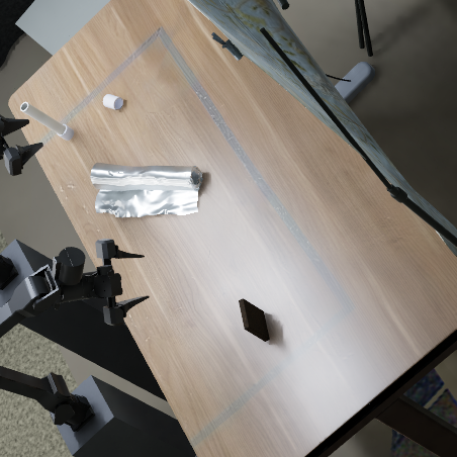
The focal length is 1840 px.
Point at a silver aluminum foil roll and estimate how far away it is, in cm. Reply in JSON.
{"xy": [122, 184], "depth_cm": 450.3}
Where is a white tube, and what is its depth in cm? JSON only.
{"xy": [49, 121], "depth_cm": 466.1}
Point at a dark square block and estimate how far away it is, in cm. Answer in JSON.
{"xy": [252, 321], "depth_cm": 404.5}
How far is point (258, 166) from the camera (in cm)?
429.6
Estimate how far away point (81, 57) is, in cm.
482.2
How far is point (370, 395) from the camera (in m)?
3.857
